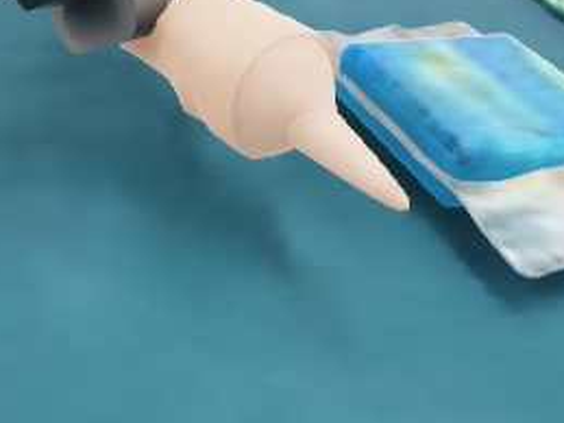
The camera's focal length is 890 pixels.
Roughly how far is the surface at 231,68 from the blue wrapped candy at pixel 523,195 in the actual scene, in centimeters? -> approx. 4.6 cm
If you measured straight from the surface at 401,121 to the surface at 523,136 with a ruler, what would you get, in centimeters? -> approx. 1.8 cm
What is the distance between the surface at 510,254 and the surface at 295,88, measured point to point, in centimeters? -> approx. 3.4 cm
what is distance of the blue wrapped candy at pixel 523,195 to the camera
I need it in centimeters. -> approx. 12.3 cm
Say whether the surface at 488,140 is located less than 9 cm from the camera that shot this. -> no
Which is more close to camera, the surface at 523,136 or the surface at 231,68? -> the surface at 231,68
